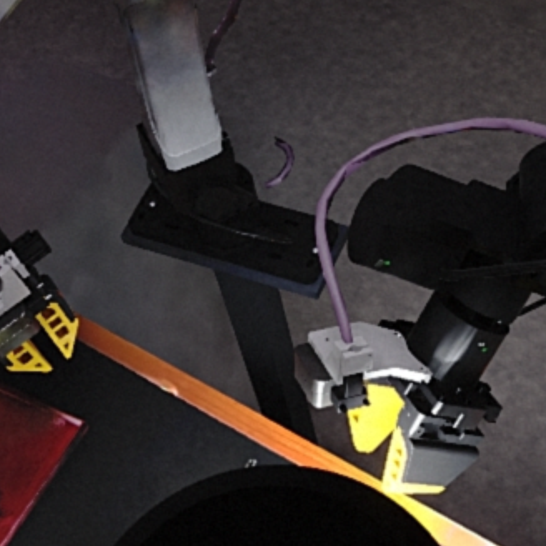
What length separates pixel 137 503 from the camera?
3.063ft

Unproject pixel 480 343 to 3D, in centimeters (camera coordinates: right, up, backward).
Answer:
(13.6, -4.6, -72.3)

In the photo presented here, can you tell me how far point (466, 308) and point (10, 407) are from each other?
18.16 inches

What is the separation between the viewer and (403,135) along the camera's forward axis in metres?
0.736

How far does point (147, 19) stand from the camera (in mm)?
806

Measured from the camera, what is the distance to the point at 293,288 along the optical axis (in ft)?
3.387

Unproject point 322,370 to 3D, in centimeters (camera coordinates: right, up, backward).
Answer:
(3.2, -6.4, -72.3)

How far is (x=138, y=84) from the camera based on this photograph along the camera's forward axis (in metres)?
0.880

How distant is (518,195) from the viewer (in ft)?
2.326

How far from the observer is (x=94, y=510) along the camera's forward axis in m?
0.936

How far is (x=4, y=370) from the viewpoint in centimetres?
102.8

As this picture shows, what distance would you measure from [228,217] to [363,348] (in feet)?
1.073

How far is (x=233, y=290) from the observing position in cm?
112.9

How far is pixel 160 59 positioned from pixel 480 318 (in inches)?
12.37

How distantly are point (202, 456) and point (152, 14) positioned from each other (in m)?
0.375

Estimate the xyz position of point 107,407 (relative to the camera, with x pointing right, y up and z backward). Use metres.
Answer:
(-0.149, -0.120, -0.991)

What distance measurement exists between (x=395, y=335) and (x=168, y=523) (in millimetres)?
214
